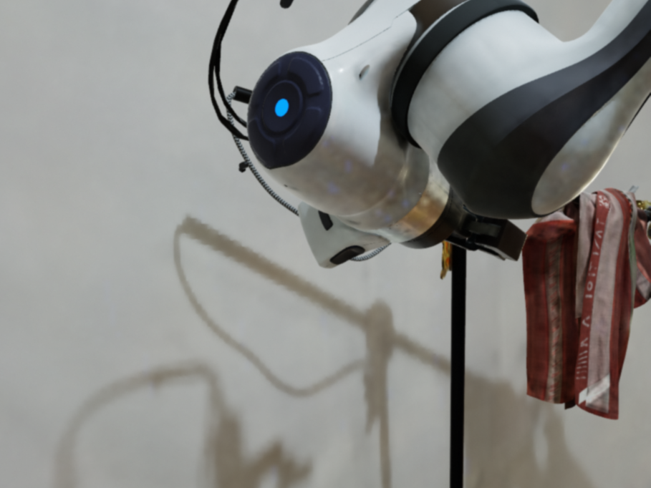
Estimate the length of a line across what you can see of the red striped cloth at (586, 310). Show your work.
Real span ≈ 31.6 cm
Endpoints: (586, 192), (586, 411)
Span in the image = 411 − 192 = 219 px
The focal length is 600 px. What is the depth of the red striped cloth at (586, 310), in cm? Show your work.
Depth = focal length × real span / span in the image = 600 × 31.6 / 219 = 86.6 cm
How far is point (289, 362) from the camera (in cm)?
90.2
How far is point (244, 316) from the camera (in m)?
0.842
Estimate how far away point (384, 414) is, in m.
1.046
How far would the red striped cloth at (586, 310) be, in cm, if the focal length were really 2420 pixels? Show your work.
Depth = focal length × real span / span in the image = 2420 × 31.6 / 219 = 349.2 cm
